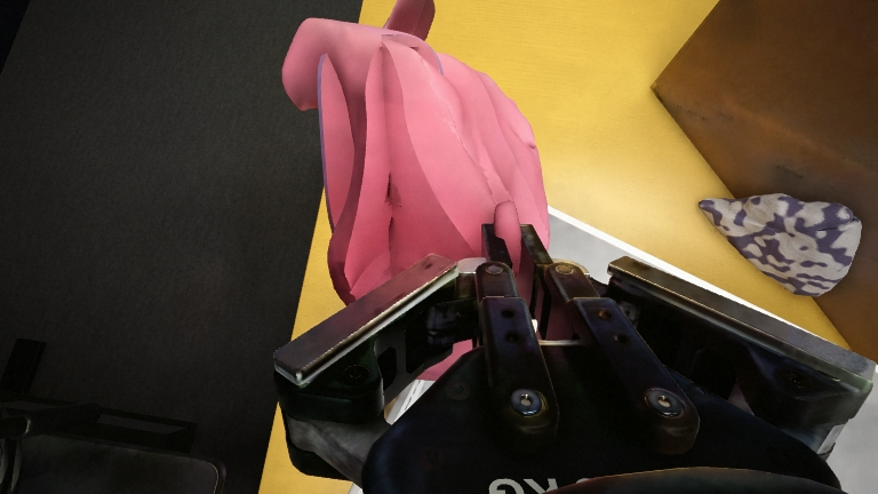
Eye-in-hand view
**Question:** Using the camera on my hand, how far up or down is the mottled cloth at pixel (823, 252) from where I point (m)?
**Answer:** Moving 0.108 m down aligns it.

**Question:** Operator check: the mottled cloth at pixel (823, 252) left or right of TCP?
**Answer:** From what I can see, right.

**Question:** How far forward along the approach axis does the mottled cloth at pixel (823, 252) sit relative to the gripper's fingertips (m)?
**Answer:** I'd say 0.207 m.

